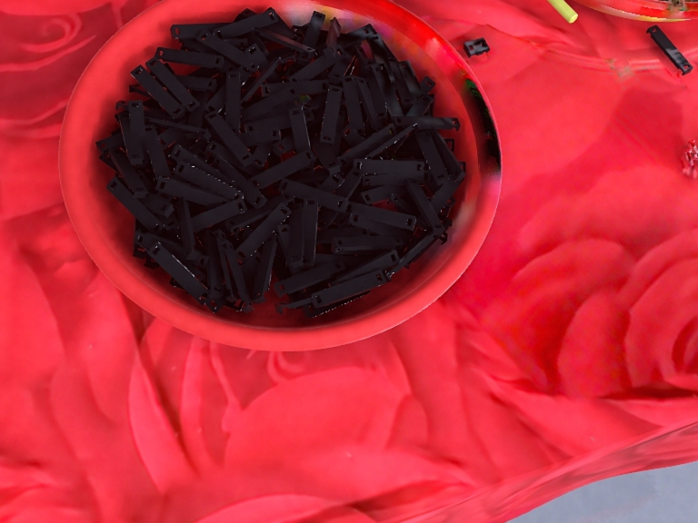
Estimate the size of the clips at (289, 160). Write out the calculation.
True size ≈ 20.9 cm
Endpoints: (117, 198), (459, 123)
Size in the image = √((459 − 117)² + (198 − 123)²) = 350 px
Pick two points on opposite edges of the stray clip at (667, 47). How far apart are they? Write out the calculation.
True size ≈ 4.3 cm
Endpoints: (650, 27), (688, 72)
Size in the image = √((688 − 650)² + (72 − 27)²) = 59 px
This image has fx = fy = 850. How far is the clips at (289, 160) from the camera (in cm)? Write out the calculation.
Depth = focal length × true size ÷ size in the image = 850 × 20.9 ÷ 350 = 50.8 cm
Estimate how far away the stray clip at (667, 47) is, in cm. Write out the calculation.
Depth = focal length × true size ÷ size in the image = 850 × 4.3 ÷ 59 = 61.9 cm
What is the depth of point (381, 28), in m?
0.554
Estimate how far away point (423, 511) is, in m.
0.444
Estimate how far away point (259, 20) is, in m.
0.539
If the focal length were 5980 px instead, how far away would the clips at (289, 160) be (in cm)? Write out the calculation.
Depth = focal length × true size ÷ size in the image = 5980 × 20.9 ÷ 350 = 357.1 cm
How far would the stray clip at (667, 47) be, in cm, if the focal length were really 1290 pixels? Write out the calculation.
Depth = focal length × true size ÷ size in the image = 1290 × 4.3 ÷ 59 = 94.0 cm
